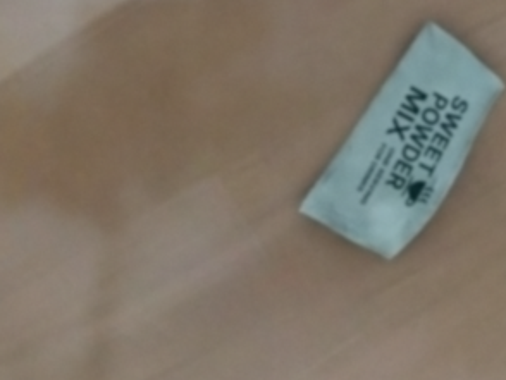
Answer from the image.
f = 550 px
How big is the white sweetener packet at x=436, y=128 along its longest side?
=> It's about 0.059 m long.
depth of the white sweetener packet at x=436, y=128
=> That's 0.138 m.
